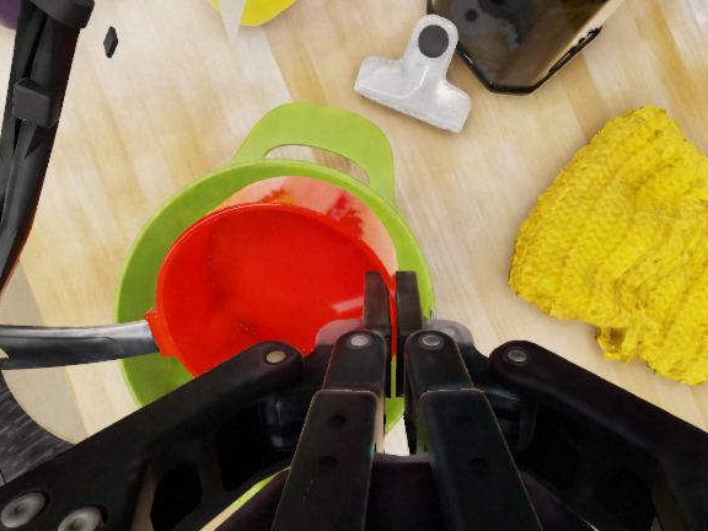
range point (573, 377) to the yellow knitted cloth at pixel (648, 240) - 288 millimetres
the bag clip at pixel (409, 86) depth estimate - 349 millimetres
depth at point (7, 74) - 371 millimetres
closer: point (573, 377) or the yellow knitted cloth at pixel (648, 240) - Point (573, 377)
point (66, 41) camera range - 90 millimetres
